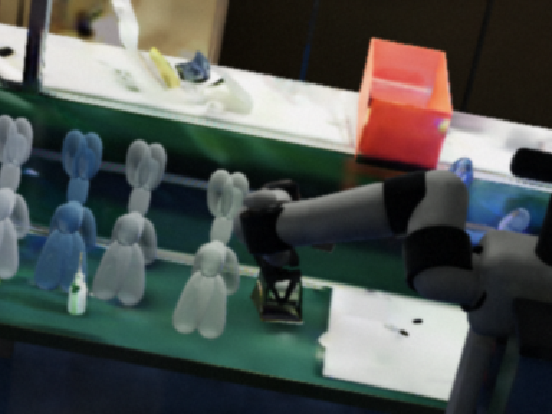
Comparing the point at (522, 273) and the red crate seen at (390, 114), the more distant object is the red crate seen at (390, 114).
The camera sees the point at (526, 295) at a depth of 1.80 metres.
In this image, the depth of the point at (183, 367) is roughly 2.32 metres.
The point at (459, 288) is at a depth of 1.81 metres.
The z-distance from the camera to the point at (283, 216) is 1.95 metres.
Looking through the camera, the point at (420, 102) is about 3.58 metres away.
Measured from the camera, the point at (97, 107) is 3.23 metres away.
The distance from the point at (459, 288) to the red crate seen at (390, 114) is 1.36 metres.
